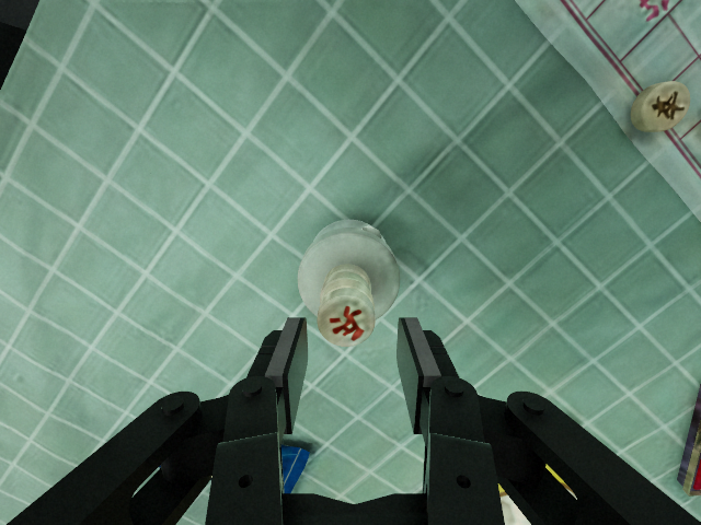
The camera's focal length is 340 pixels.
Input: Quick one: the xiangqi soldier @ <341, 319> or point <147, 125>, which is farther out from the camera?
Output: point <147, 125>
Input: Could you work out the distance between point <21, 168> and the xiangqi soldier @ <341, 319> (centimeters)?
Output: ~22.1 cm
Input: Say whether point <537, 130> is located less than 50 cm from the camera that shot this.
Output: yes
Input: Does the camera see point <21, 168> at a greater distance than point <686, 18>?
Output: yes
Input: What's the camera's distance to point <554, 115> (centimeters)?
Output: ~19.5 cm
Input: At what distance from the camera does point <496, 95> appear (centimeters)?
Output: ~19.2 cm
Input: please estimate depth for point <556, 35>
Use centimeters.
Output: ~18.1 cm
